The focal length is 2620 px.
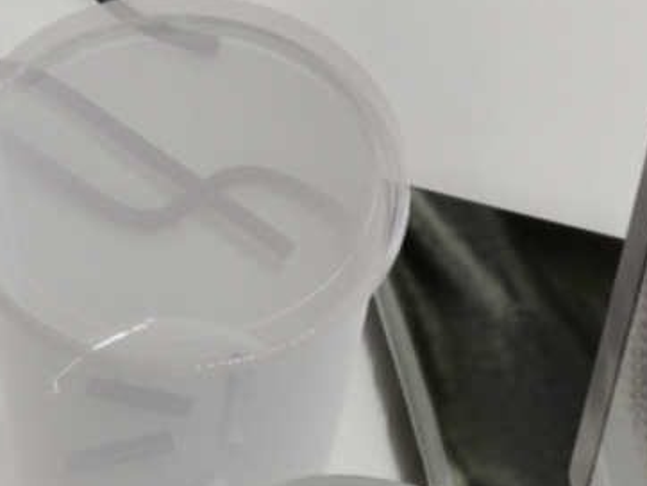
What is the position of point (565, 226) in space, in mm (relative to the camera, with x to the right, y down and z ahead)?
(70, -5, 764)

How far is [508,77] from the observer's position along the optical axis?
2.724 ft

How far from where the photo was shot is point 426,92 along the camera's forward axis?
0.82 metres

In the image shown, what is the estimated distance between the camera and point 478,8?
0.85m

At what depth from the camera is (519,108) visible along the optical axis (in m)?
0.82

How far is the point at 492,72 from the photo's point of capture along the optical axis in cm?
83.1

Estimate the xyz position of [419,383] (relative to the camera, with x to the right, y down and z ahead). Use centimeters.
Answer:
(2.7, 3.9, 73.4)

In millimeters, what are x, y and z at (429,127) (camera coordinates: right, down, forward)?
(33, -36, 817)

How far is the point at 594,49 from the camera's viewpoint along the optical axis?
839 mm

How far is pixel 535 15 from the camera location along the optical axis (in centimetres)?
84.6

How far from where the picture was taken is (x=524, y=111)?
0.82 meters

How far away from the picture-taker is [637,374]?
1.838 ft
